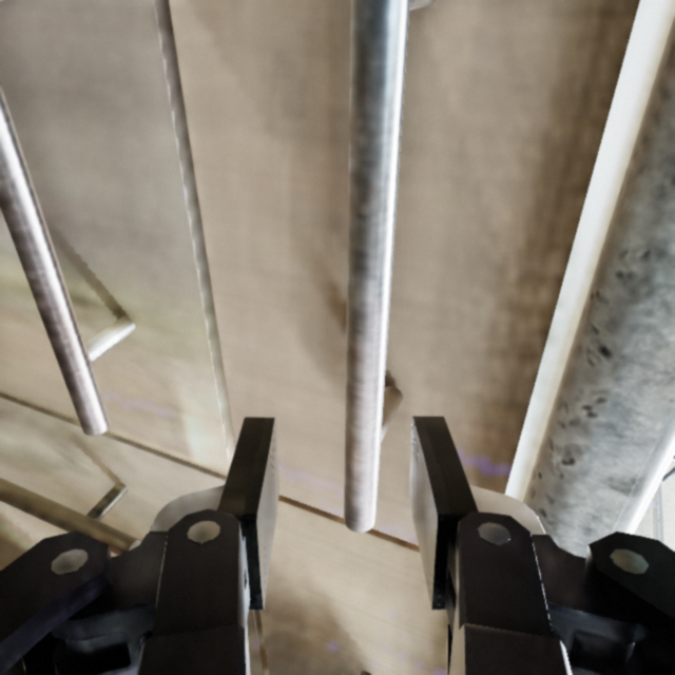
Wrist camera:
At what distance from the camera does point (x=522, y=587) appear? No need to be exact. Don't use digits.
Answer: eight centimetres
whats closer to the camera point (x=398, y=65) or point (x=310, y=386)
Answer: point (x=398, y=65)
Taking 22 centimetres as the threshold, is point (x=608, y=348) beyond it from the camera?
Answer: no
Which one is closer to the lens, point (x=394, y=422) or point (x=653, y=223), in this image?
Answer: point (x=653, y=223)
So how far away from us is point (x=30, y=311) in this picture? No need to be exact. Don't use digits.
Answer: twenty-eight centimetres
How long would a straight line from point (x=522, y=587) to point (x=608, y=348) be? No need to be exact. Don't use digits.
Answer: seven centimetres
